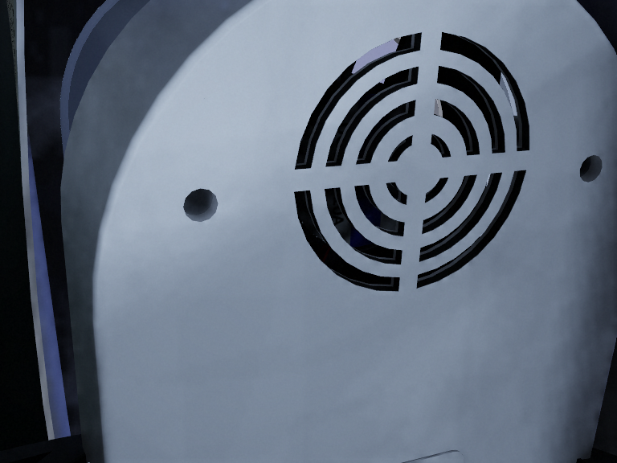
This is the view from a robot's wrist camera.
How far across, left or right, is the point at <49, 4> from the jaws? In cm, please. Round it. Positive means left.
+8
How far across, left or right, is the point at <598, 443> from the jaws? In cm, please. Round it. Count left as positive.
-5
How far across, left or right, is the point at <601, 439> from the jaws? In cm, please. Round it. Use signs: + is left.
-5
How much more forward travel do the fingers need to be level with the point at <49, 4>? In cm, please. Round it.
10
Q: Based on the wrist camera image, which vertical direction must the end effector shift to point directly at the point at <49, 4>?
up
